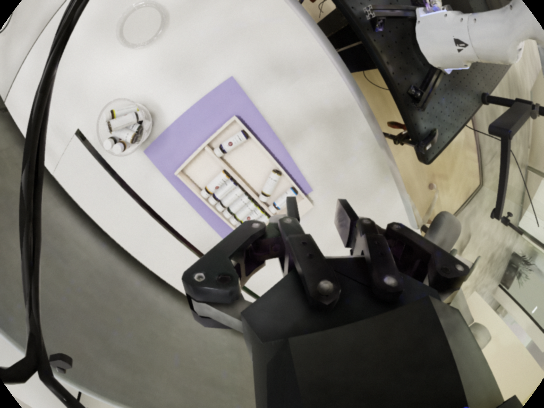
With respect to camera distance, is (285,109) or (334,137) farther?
(334,137)

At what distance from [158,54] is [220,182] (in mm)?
324

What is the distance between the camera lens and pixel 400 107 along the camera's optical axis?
0.46 meters

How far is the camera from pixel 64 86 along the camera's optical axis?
319mm

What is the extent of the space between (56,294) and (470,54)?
0.99 metres

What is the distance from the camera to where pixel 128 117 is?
35.0 centimetres

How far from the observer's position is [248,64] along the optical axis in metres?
0.40

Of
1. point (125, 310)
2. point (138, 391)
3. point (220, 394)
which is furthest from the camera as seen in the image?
point (220, 394)

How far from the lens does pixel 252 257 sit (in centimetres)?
12.4

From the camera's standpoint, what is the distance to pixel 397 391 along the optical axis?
2.5 centimetres

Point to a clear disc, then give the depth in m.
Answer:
[139,33], 0.320 m

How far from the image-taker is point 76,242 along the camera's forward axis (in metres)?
0.41

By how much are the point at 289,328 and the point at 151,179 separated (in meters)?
0.51

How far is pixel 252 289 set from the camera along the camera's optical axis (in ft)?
2.19

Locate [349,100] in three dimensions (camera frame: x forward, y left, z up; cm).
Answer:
(47.2, -18.7, 24.8)

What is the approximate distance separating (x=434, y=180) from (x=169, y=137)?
6.382 feet

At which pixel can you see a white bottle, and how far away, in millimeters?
(126, 120), 349 millimeters

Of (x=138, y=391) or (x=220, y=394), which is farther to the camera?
(x=220, y=394)

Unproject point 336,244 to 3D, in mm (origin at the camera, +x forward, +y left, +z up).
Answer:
(647, -194, -123)
